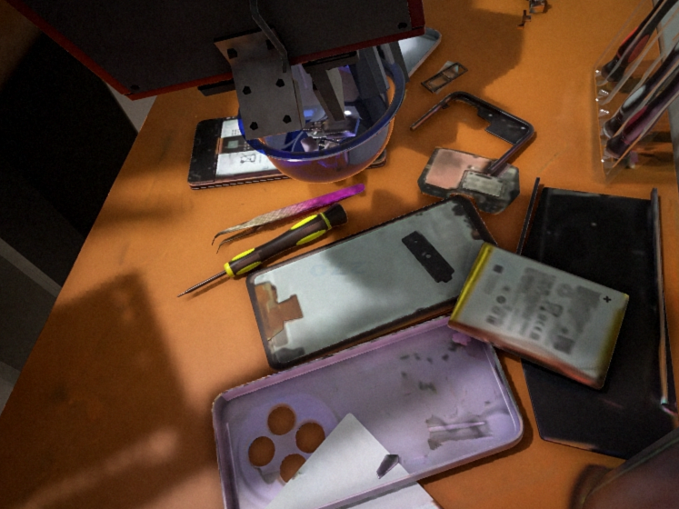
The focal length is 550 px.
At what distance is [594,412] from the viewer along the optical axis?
31.4 cm

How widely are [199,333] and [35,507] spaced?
0.472 ft

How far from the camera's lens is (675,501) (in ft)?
0.56

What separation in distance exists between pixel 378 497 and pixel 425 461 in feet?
0.11

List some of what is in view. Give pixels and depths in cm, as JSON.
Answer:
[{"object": "curved tweezers", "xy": [276, 214], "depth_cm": 42.0}, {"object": "lavender phone case", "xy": [459, 416], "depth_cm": 32.5}]

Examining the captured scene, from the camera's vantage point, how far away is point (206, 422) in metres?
0.35

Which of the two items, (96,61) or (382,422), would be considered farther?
(382,422)

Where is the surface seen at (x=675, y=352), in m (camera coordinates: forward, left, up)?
(0.328, -0.201, -0.058)

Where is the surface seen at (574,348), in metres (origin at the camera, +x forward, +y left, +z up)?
(0.325, -0.139, -0.056)

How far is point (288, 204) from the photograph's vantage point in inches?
17.09

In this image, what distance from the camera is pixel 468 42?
0.50m

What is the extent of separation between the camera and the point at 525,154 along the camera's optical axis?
42.3cm

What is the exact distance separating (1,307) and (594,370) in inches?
56.67

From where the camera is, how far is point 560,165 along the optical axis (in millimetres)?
412

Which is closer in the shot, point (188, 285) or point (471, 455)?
point (471, 455)

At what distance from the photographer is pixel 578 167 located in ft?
1.34

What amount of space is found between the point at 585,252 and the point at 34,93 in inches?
20.26

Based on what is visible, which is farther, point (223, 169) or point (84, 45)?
point (223, 169)
